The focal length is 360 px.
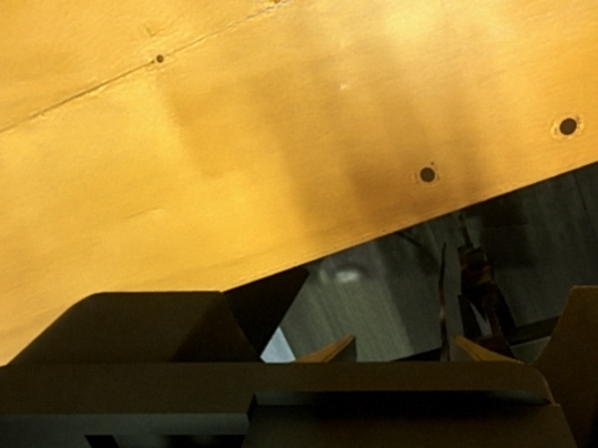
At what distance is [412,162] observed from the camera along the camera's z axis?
0.617 ft

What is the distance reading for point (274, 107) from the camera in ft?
0.67

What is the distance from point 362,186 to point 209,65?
0.361ft

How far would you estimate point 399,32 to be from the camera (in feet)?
0.54

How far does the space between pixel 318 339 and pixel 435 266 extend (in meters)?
0.49

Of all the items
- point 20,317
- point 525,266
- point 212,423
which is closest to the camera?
point 212,423

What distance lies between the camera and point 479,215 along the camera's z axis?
3.135 ft

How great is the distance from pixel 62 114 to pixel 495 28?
25.6 centimetres

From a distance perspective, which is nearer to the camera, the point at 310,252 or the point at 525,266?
the point at 310,252

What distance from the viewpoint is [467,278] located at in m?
0.28

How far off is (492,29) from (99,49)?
220 millimetres

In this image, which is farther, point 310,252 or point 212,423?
point 310,252

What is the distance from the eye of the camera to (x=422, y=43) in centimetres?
16.2

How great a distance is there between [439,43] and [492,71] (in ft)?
0.10

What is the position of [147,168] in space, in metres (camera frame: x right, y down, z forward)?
(-0.082, -0.039, 0.246)

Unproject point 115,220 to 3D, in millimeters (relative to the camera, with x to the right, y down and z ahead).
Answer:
(-103, -9, 267)

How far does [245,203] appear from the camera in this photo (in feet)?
0.76

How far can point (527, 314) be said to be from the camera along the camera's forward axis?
3.474ft

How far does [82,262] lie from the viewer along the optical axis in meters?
0.29

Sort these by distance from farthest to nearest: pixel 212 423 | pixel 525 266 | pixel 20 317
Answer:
pixel 525 266 → pixel 20 317 → pixel 212 423

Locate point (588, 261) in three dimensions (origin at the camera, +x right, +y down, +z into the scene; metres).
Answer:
(0.896, 0.123, 0.928)

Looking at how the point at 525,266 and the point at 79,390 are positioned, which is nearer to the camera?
the point at 79,390

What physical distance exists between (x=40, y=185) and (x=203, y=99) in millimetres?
124
